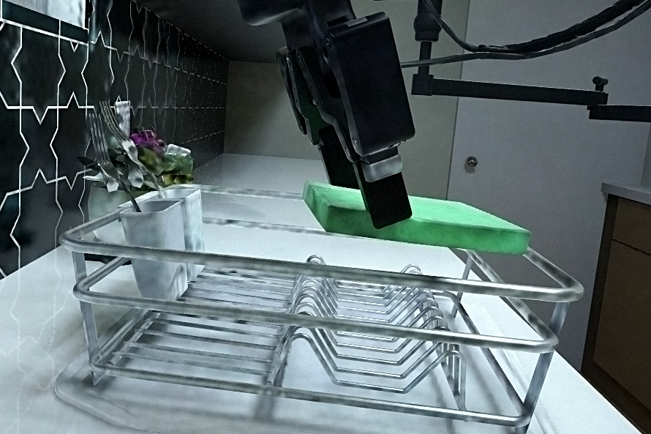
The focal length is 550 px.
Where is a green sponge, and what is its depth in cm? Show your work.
Location: (346, 208)
Edges: (306, 204), (530, 237)
Apparent size = √((530 − 306)² + (237 − 204)²) = 226 px
True size ≈ 12.4 cm
Depth = focal length × true size / apparent size = 550 × 12.4 / 226 = 30.2 cm
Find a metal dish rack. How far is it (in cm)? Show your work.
Location: (352, 277)
Edges: (76, 284), (557, 347)
Apparent size = √((557 − 76)² + (347 − 284)²) = 485 px
True size ≈ 35.7 cm
Depth = focal length × true size / apparent size = 550 × 35.7 / 485 = 40.5 cm
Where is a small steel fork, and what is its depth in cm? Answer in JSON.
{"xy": [104, 165], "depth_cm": 53.5}
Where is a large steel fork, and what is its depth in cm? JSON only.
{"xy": [132, 151], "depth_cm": 61.7}
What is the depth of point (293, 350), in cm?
53.7
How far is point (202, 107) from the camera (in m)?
1.959
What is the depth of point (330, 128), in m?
0.352
